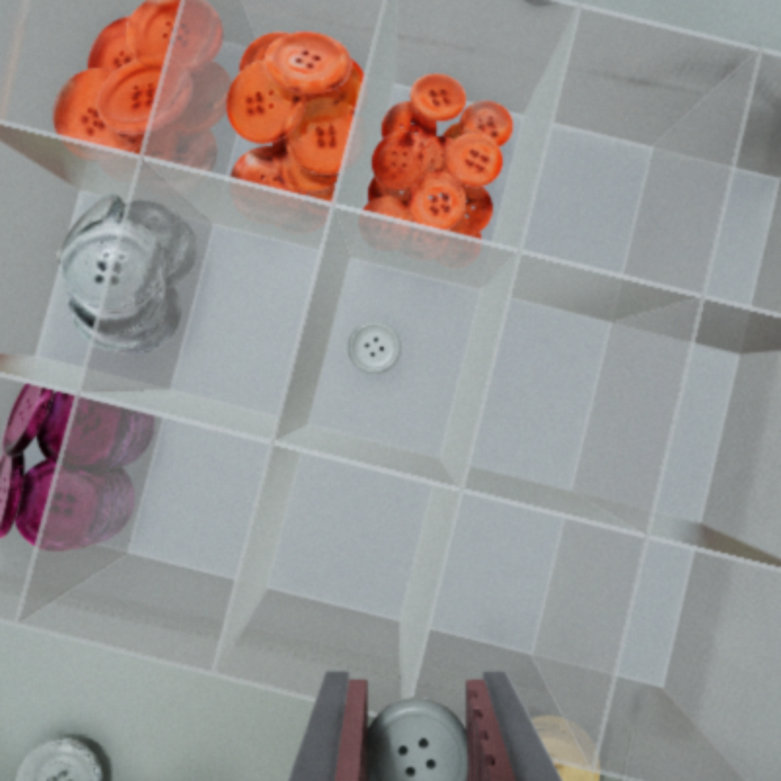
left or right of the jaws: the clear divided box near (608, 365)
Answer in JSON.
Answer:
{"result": "right"}
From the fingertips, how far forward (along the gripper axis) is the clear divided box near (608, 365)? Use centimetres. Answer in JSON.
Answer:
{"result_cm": 7.1}
